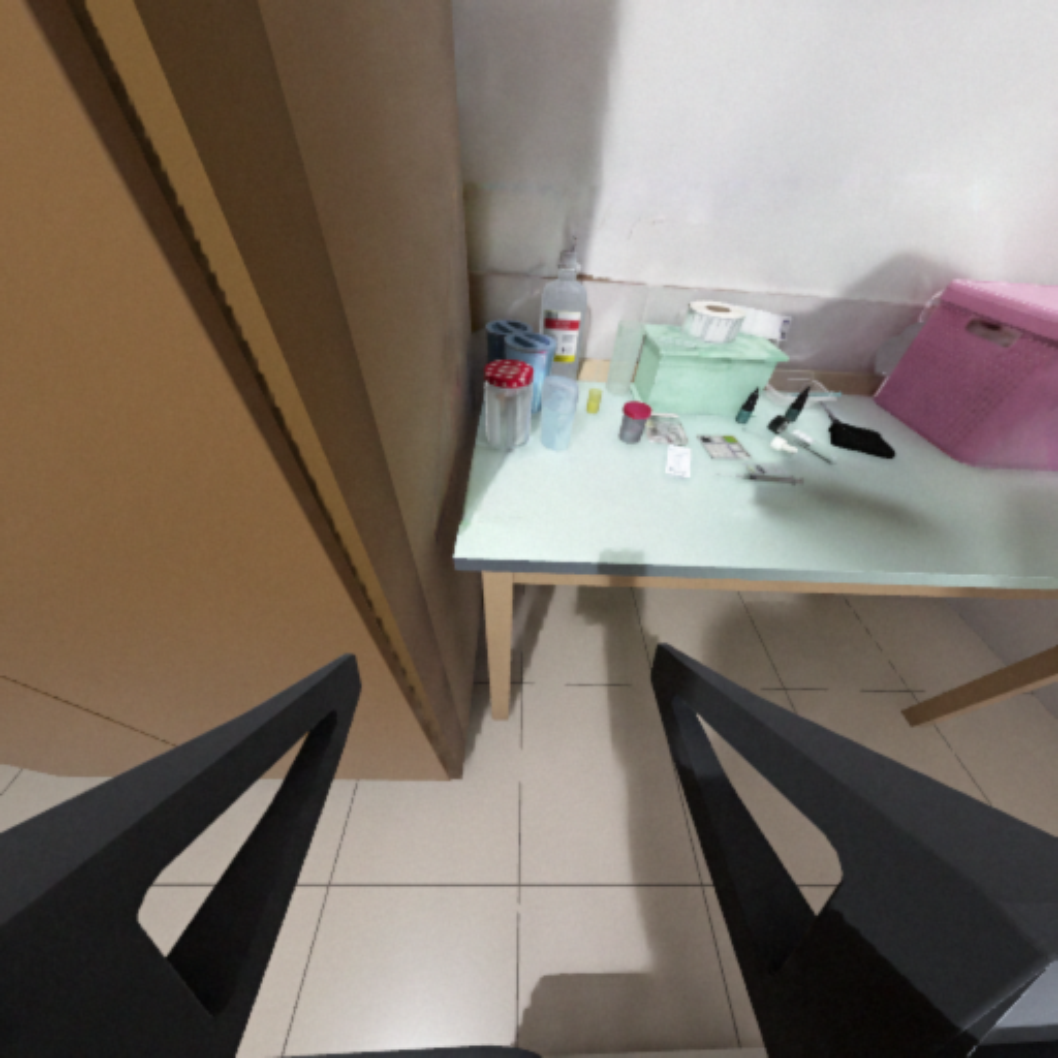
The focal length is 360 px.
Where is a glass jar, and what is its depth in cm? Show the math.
Pixel: (501, 432)
Endpoints: (509, 388), (509, 448)
Size in the image = 448 - 388 = 60 px
Real size ≈ 9.7 cm
Distance = focal length · real size / size in the image = 360 · 9.7 / 60 = 58.2 cm
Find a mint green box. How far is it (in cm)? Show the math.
Pixel: (682, 387)
Endpoints: (704, 415), (713, 343)
Size in the image = √((713 - 704)² + (415 - 343)²) = 73 px
Real size ≈ 13.2 cm
Distance = focal length · real size / size in the image = 360 · 13.2 / 73 = 65.1 cm
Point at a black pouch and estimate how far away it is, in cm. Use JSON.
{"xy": [848, 441], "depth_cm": 66.2}
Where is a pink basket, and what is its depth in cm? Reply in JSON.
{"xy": [966, 383], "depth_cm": 64.6}
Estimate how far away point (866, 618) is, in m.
1.289
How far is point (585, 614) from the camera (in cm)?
124.2
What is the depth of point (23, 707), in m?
0.472
